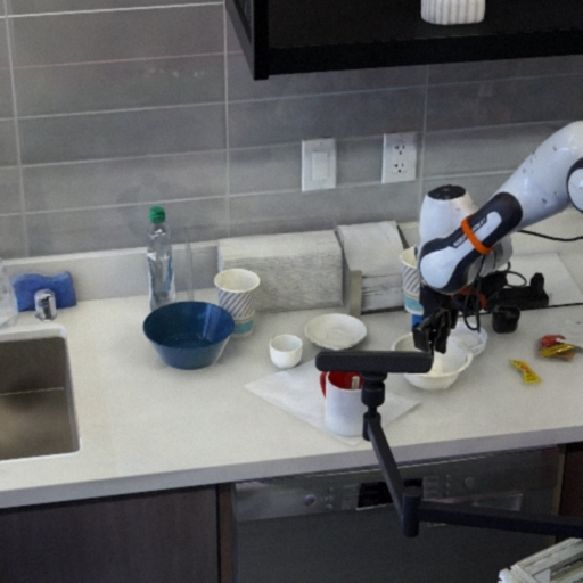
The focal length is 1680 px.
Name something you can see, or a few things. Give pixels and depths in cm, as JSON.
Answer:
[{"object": "green capped bottle", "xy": [162, 272], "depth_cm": 330.2}, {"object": "blue bowl", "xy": [179, 333], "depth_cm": 328.4}, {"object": "white paper sheet", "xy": [287, 392], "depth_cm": 313.5}, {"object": "paper cup", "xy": [236, 285], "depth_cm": 330.6}]

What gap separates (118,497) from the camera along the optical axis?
9.696 ft

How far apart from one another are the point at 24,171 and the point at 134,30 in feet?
1.17

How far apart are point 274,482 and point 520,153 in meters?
0.92

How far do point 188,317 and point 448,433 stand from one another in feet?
1.92

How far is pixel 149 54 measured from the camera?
3172 mm

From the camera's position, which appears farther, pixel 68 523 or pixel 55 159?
pixel 55 159

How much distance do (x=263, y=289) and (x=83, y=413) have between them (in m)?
0.48

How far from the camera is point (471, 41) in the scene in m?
2.92

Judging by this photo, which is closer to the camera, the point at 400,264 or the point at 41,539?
the point at 41,539

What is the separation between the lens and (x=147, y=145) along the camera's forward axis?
10.729ft

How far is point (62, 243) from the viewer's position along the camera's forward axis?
3.35 metres

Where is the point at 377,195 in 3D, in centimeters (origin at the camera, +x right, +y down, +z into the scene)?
(17.6, -19.7, 342.9)

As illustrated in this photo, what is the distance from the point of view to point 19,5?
120.98 inches

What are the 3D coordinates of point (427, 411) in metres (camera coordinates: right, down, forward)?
(0.251, 0.221, 3.087)

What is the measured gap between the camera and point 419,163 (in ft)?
11.18

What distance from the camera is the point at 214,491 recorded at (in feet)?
9.81
